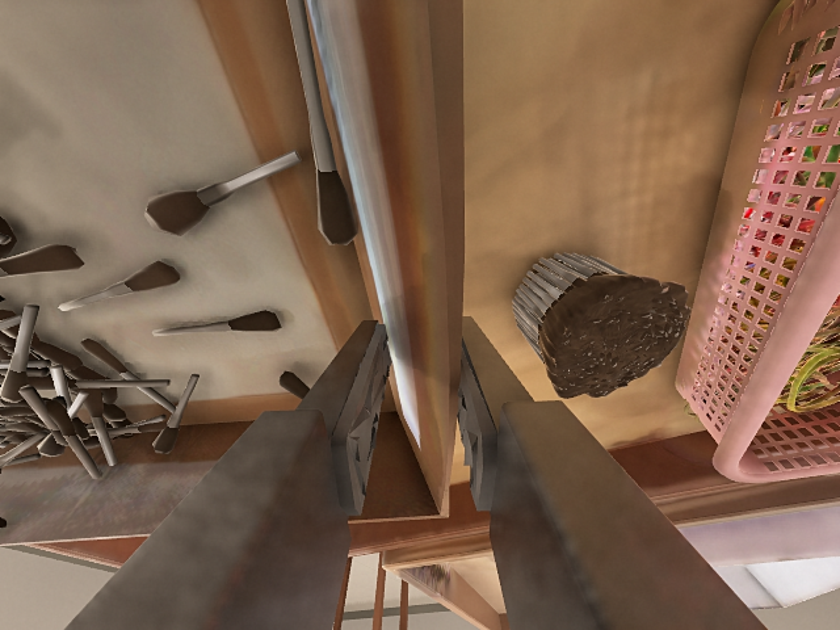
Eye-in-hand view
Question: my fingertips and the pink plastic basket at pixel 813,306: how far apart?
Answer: 12.6 cm

